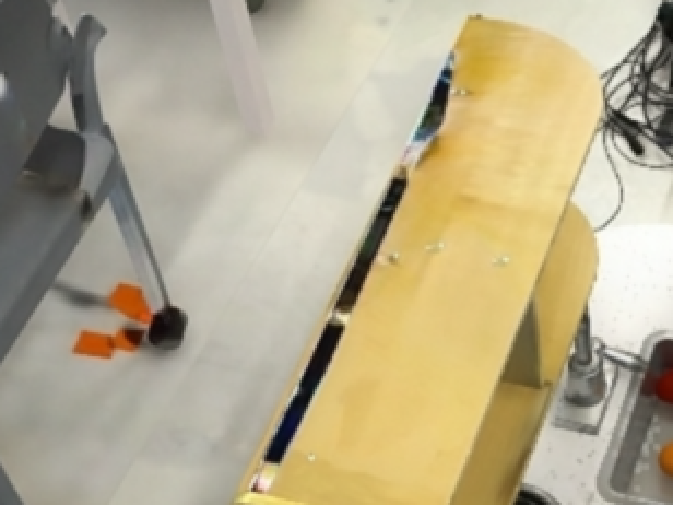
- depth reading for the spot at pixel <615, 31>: 3.13 m
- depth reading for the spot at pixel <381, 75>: 3.15 m
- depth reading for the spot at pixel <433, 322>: 1.43 m
